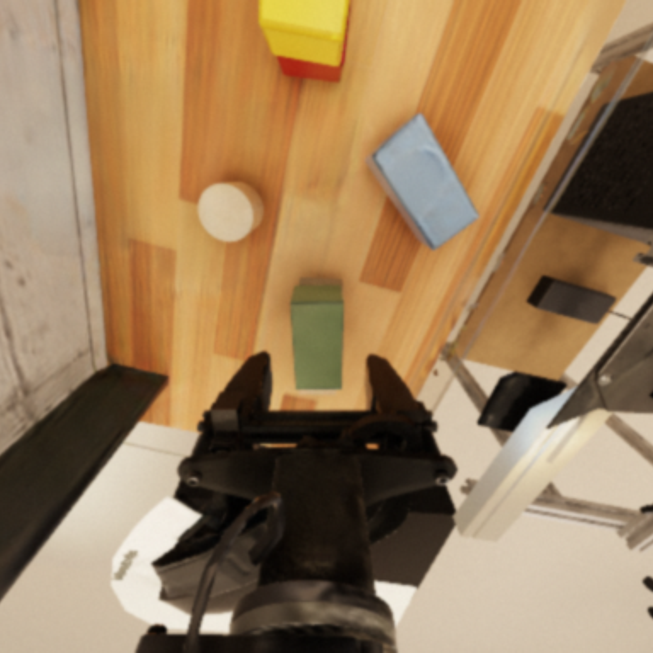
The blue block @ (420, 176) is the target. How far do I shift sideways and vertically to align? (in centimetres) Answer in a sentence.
Translate 5.1 cm to the right and 9.5 cm up.
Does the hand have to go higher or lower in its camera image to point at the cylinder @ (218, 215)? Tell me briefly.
Needs to go up.
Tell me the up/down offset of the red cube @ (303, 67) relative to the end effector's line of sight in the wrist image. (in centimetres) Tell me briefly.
A correction of 14.0 cm up.
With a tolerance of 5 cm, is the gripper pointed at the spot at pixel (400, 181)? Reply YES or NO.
NO
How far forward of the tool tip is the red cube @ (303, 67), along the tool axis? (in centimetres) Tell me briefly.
3.7 cm from the fingertips.
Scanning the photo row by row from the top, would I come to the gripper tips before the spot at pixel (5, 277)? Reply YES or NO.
NO.
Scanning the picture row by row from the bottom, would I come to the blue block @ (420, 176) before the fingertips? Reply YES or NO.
NO.
